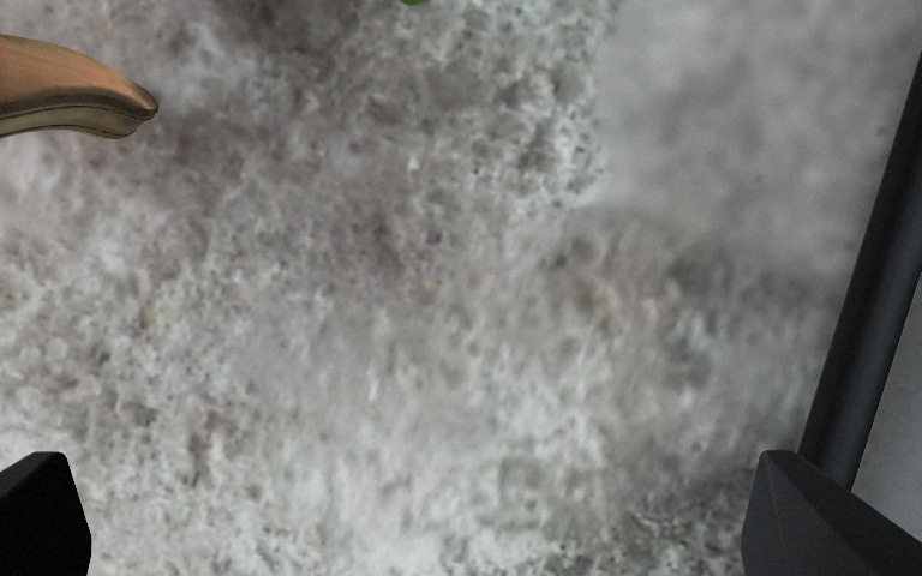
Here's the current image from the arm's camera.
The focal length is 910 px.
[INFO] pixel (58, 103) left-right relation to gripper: left
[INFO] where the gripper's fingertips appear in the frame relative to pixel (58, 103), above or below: below
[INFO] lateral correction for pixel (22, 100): left
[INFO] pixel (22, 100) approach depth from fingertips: 33.1 cm
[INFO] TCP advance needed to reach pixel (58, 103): 38.5 cm
